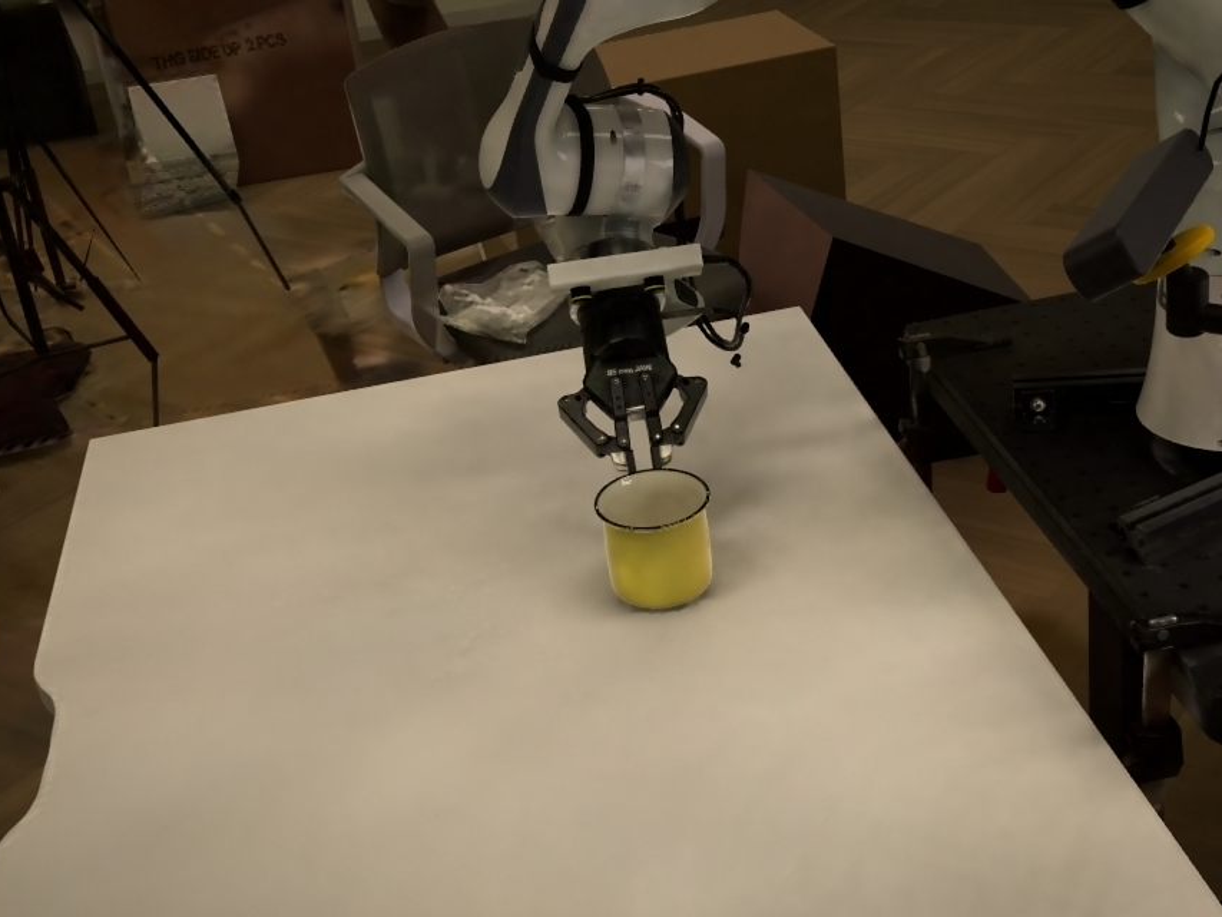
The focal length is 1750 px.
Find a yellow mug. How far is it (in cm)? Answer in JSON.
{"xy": [636, 503], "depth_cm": 149.5}
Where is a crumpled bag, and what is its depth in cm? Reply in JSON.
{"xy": [512, 287], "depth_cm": 287.6}
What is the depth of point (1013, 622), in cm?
137.6
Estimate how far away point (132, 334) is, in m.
2.89
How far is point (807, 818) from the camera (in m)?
1.20
